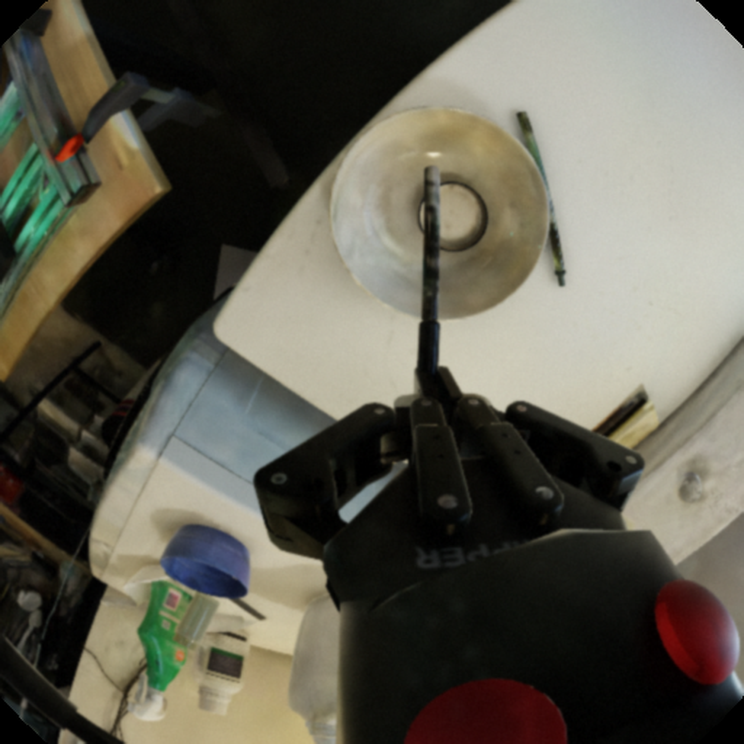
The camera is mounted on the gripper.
Q1. how far r the fingers from the blue cup at (209, 561)
A1. 288mm

